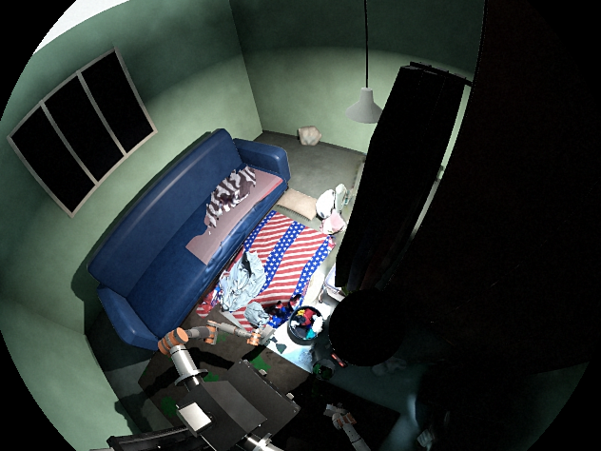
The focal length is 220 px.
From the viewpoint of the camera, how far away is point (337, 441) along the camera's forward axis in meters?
0.97

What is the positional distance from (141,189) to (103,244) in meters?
0.82

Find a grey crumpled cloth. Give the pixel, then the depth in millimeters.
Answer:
[260, 318], 1556 millimeters

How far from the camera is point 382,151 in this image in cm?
63.2

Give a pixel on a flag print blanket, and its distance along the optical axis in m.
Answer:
(285, 273), 1.802 m

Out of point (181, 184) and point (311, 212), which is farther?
point (311, 212)

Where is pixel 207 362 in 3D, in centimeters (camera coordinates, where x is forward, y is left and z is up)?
(140.6, 74.0, -109.5)

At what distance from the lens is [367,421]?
1036 millimetres

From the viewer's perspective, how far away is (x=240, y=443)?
542 mm

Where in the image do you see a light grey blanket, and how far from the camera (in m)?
(243, 277), 1.776 m

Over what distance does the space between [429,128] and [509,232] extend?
44.4 cm

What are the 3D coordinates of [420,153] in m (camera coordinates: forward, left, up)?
(0.575, -0.365, 0.218)

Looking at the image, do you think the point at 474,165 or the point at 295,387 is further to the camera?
the point at 295,387

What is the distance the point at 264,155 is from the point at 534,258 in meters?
2.09

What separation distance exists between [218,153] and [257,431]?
2238 mm

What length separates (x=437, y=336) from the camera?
4.275ft

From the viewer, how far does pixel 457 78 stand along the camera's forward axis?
43.2 centimetres

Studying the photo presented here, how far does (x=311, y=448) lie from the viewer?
37.61 inches

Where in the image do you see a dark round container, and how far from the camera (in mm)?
(302, 332), 1502 mm

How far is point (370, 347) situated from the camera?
2.906ft

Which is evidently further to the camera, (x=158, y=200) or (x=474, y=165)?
(x=158, y=200)
